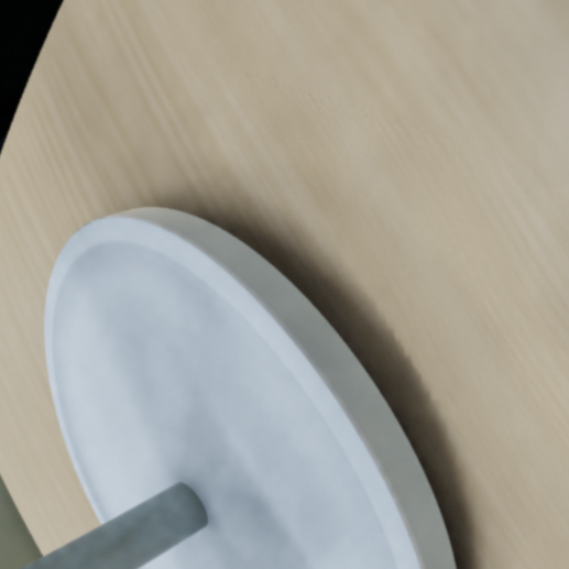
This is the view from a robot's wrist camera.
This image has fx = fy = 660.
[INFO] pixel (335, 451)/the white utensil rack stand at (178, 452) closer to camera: pixel (335, 451)
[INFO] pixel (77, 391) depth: 10.8 inches
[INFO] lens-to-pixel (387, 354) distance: 6.6 inches
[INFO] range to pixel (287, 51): 6.5 inches
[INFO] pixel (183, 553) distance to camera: 9.7 inches
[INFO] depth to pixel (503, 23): 4.8 inches
